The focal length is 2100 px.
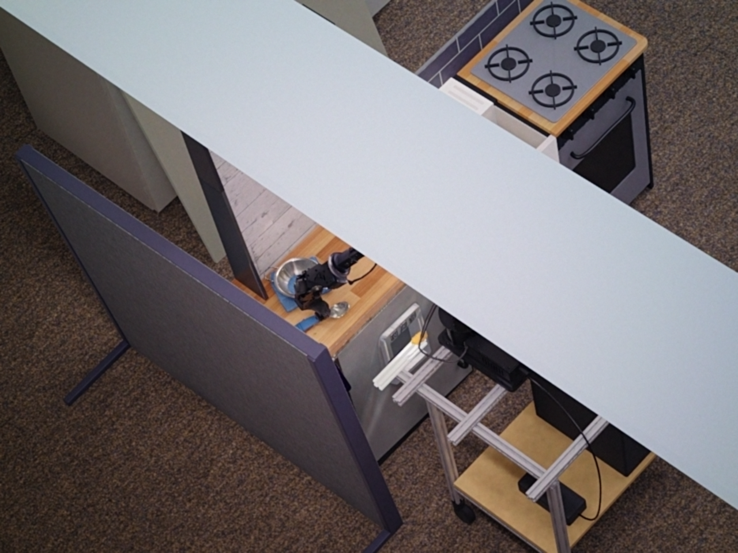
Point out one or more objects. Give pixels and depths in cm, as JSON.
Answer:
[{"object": "silver metal pot", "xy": [296, 264], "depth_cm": 424.6}]

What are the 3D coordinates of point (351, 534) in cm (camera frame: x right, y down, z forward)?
(-3.6, 55.2, 450.1)

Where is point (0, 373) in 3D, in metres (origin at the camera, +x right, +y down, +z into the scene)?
(-0.855, 0.226, 4.886)

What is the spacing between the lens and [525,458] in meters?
3.962

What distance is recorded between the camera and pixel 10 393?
15.913ft

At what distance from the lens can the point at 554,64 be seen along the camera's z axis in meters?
4.463

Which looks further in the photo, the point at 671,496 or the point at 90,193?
the point at 671,496

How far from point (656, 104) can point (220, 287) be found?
4.919ft

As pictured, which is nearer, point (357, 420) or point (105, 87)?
point (357, 420)

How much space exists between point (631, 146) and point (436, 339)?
66.0 centimetres

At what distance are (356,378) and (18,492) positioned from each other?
2.938 feet

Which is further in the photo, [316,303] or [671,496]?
[671,496]

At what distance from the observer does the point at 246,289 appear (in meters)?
4.262

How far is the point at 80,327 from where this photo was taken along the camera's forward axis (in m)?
4.925

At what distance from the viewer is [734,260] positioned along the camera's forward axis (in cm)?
474.4

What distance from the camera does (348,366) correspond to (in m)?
4.246

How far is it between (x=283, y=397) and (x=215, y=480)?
0.484 meters

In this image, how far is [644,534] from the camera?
14.410 ft
